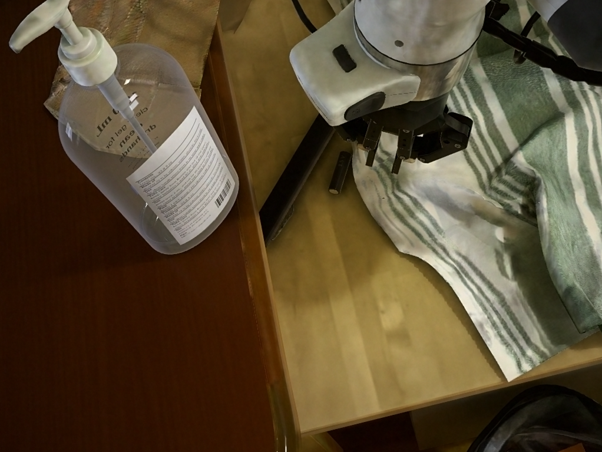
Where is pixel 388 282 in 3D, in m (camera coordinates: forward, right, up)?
(0.742, 0.091, -0.059)

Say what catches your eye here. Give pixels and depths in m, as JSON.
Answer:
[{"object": "long black bar", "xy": [281, 199], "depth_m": 0.780}, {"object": "clear pump bottle", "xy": [150, 119], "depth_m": 0.467}]

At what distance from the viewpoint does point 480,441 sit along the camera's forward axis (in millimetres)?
1008

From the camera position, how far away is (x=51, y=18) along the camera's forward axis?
1.290 feet

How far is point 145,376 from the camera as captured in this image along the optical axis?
0.577 metres

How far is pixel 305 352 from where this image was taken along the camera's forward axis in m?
0.727

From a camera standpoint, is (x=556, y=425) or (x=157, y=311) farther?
(x=556, y=425)

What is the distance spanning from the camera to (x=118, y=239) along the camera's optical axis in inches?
25.05

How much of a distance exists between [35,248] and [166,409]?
7.98 inches

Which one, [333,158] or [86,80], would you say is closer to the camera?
[86,80]

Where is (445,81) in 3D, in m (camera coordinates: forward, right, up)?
(0.495, 0.100, 0.101)

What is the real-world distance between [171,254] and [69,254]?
3.83 inches

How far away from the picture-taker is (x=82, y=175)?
67.2cm

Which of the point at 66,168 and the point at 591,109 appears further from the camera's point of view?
the point at 591,109

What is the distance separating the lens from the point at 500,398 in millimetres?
1107

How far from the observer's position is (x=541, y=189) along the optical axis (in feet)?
2.290

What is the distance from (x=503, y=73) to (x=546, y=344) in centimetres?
31.3

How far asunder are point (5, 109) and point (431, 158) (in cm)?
43.2
